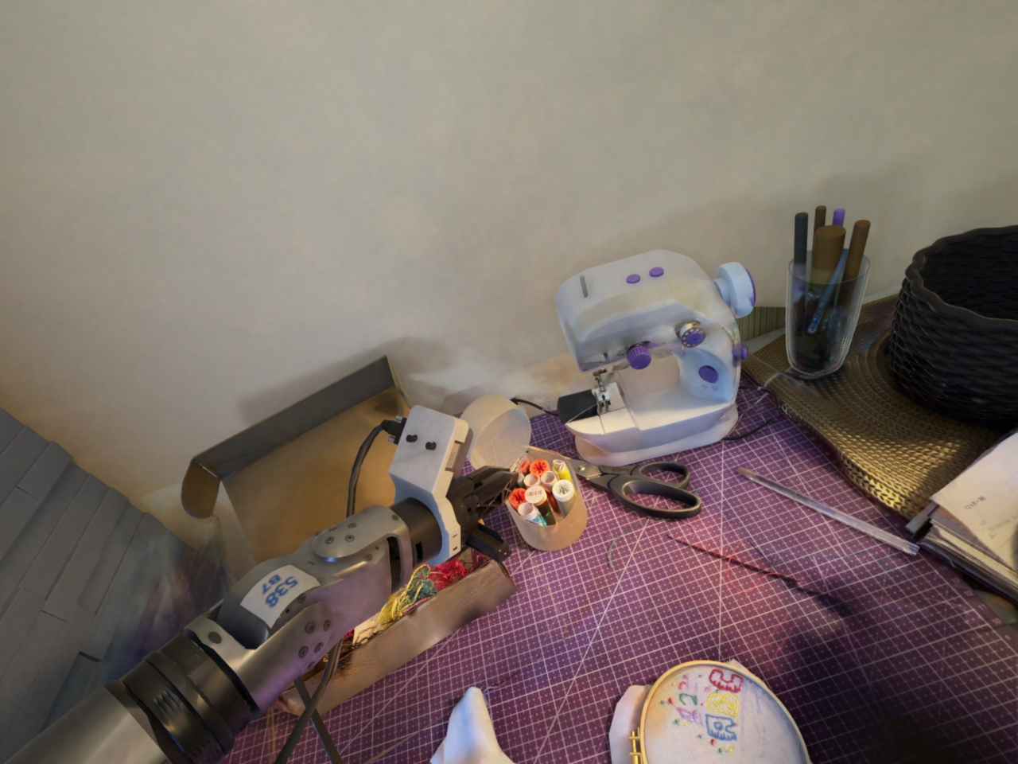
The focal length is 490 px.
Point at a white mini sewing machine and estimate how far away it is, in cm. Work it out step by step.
Pixel: (633, 411)
Endpoints: (616, 261), (662, 456)
Size in pixels = √((662 - 616)² + (456 - 261)²) = 200 px
Physical size ≈ 20.4 cm
Depth = focal length × physical size / size in pixels = 490 × 20.4 / 200 = 50.0 cm
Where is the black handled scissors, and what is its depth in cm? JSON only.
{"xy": [614, 485], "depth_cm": 48.2}
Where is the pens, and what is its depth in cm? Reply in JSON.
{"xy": [828, 248], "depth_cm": 44.1}
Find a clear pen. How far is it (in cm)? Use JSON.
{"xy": [883, 534], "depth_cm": 38.2}
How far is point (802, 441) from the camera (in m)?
0.473
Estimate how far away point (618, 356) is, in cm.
41.2
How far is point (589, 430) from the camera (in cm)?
47.9
